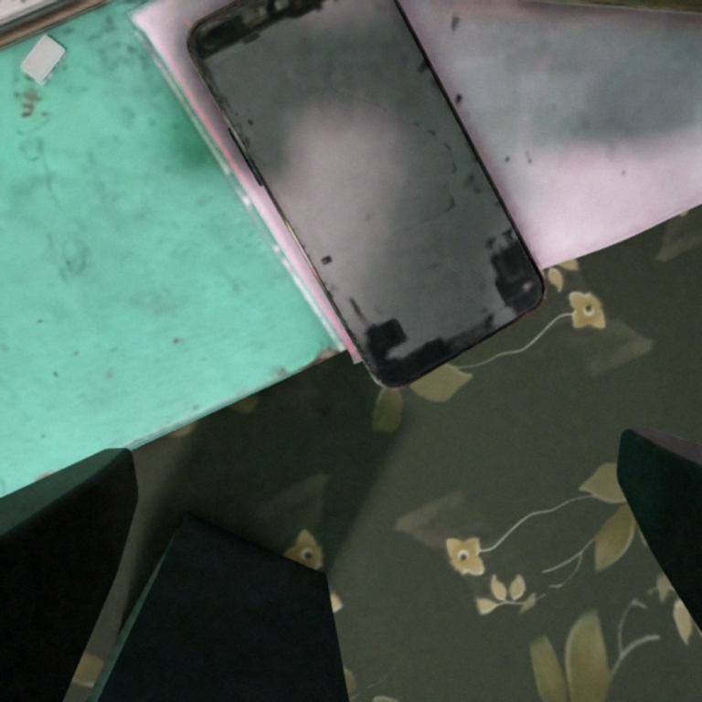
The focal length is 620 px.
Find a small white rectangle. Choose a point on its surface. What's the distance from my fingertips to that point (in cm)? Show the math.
Where the fingertips would meet: pixel (378, 466), depth ≈ 11.1 cm
Small white rectangle: pixel (50, 53), depth ≈ 22.4 cm
Forward = object depth − fingertip depth = 22.4 − 11.1 = 11.3 cm
Right of the fingertips ≈ -11.4 cm
Down from the fingertips ≈ -12.8 cm
Total distance = √(forward² + right² + down²) = √(11.3² + (-11.4)² + (-12.8)²) = 20.5 cm
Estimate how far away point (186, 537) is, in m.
0.487
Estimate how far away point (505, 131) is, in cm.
24.4
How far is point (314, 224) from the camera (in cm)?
23.1
